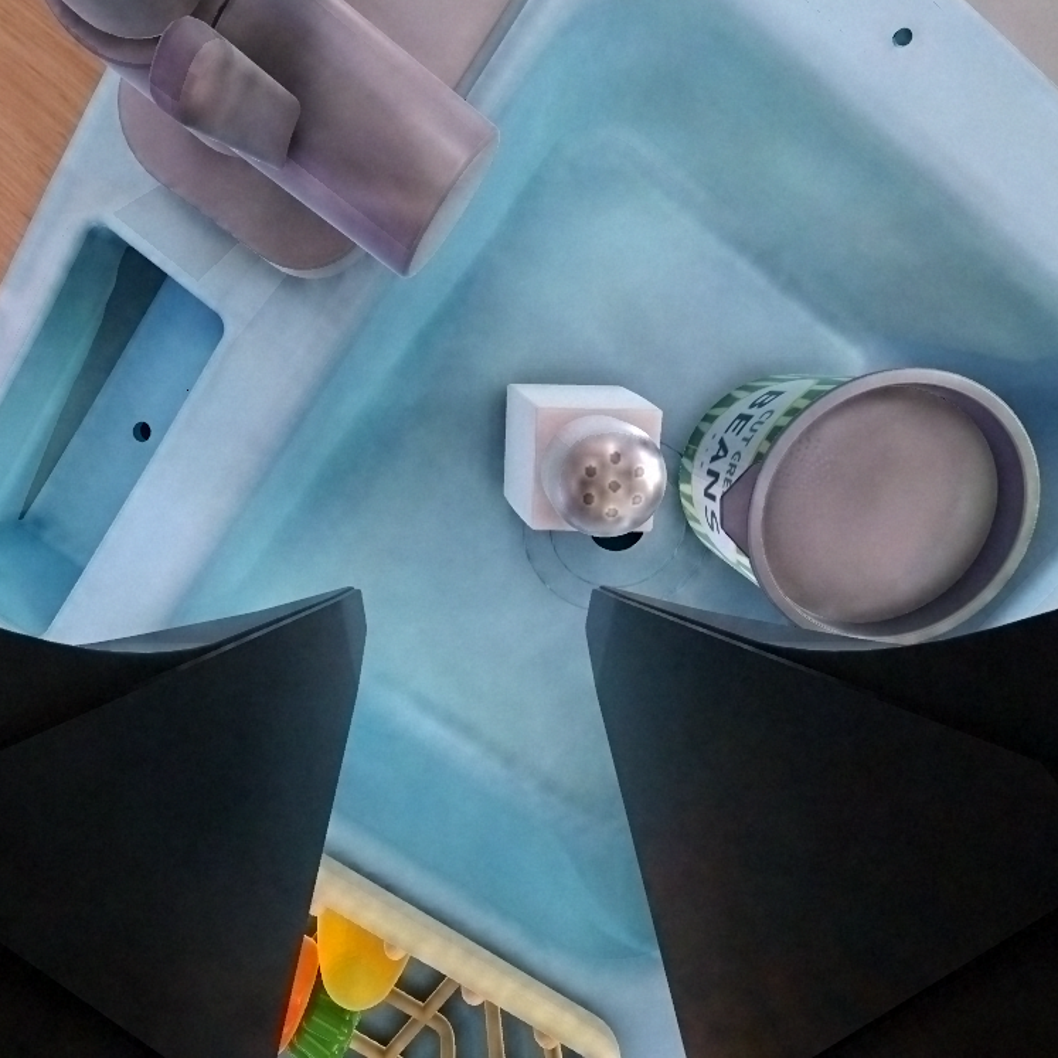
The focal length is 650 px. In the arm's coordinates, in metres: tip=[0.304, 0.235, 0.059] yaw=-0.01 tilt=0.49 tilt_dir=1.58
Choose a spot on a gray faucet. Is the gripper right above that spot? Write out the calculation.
Gray faucet: at (353, 138)
Where the gripper would land: (474, 505)
Gap right in the picture ~ -0.017 m
Gap up in the picture ~ 0.072 m
Picture right, in the arm's axes = (cos(yaw), sin(yaw)) = (cos(-0.01), sin(-0.01)) = (1.000, -0.010)
Picture up, in the arm's axes = (-sin(yaw), cos(yaw)) = (0.010, 1.000)
Move = gap right * picture right + gap up * picture up = -0.017 * (1.000, -0.010) + 0.072 * (0.010, 1.000) = (-0.016, 0.072) m
Target = tip + move = (0.304, 0.235) + (-0.016, 0.072) = (0.288, 0.307) m
Distance to move = sqrt((-0.016)**2 + 0.072**2) = 0.074 m
Lined up (within 0.02 m)? 0.074 >= 0.02, so no
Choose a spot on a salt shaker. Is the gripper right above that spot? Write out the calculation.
Salt shaker: at (570, 472)
Where the gripper would land: (474, 505)
Gap right in the picture ~ 0.019 m
Gap up in the picture ~ 0.022 m
Picture right, in the arm's axes = (cos(yaw), sin(yaw)) = (cos(-0.01), sin(-0.01)) = (1.000, -0.010)
Picture up, in the arm's axes = (-sin(yaw), cos(yaw)) = (0.010, 1.000)
Move = gap right * picture right + gap up * picture up = 0.019 * (1.000, -0.010) + 0.022 * (0.010, 1.000) = (0.019, 0.022) m
Target = tip + move = (0.304, 0.235) + (0.019, 0.022) = (0.323, 0.257) m
Distance to move = sqrt(0.019**2 + 0.022**2) = 0.029 m
Lined up (within 0.02 m)? 0.029 >= 0.02, so no
